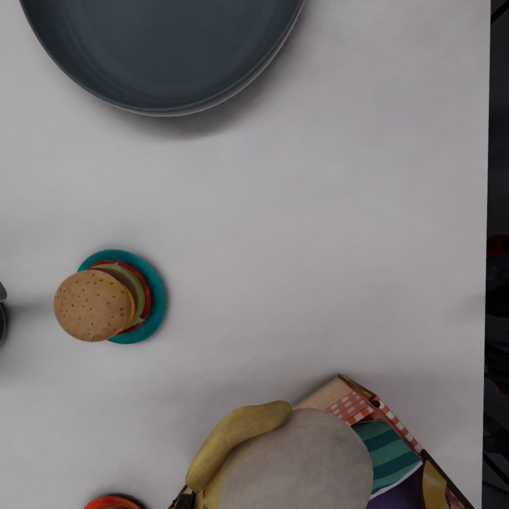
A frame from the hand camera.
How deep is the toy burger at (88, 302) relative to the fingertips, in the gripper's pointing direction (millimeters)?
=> 114 mm or so.
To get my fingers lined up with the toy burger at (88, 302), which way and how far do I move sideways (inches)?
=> Probably 5.5 in left.
